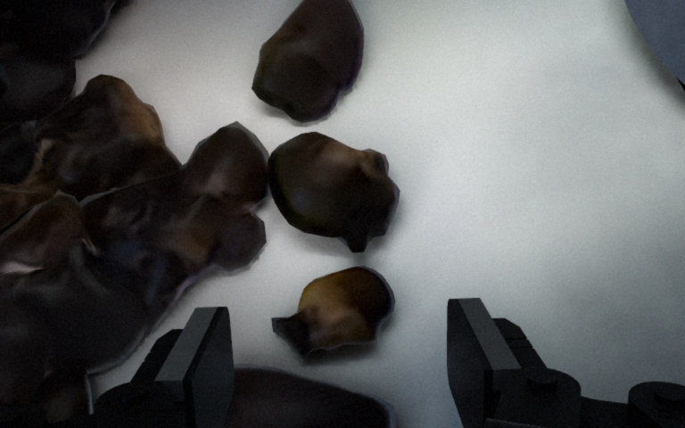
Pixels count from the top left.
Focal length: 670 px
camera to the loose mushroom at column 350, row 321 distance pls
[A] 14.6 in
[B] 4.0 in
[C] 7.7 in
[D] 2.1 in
[C] 7.7 in
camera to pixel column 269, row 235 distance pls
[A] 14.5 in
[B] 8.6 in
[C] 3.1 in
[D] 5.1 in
[B] 8.6 in
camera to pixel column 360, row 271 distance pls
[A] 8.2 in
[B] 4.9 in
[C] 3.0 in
[A] 8.2 in
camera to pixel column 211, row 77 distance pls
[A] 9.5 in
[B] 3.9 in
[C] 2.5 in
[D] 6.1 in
[A] 9.5 in
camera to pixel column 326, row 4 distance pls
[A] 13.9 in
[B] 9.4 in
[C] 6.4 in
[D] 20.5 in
[B] 9.4 in
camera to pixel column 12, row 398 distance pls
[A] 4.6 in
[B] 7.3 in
[B] 7.3 in
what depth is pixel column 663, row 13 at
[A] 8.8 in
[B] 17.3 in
[A] 8.8 in
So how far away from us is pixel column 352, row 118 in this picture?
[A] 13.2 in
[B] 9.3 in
[B] 9.3 in
